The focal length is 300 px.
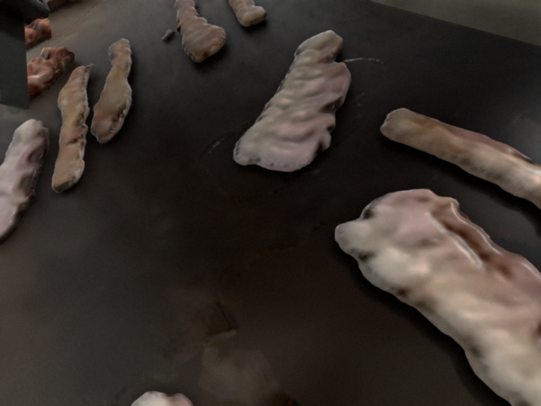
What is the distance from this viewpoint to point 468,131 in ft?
0.488

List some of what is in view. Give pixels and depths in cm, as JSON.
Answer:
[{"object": "bacon strip", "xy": [437, 138], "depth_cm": 15.2}]

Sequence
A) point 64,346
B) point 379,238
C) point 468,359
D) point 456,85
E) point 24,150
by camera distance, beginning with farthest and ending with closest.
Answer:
point 24,150
point 456,85
point 64,346
point 379,238
point 468,359

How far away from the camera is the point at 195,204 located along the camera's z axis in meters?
0.184

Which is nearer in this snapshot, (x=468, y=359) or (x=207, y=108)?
(x=468, y=359)

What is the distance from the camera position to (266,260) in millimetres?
151

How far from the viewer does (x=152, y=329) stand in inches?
5.81

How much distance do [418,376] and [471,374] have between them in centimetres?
1.7

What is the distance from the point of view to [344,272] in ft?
0.449

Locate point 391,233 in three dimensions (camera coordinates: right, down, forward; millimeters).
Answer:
(52, 13, 132)

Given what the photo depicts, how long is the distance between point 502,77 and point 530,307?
13.3 centimetres

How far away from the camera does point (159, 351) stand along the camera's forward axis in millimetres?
141

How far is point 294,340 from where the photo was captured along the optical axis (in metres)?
0.127

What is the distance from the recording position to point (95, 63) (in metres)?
0.341

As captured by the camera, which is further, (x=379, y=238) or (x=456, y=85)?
(x=456, y=85)

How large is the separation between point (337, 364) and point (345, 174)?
0.304 ft

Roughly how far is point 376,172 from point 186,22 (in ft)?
0.874

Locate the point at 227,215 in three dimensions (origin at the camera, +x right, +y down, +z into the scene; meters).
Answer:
(-0.024, 0.007, 0.172)
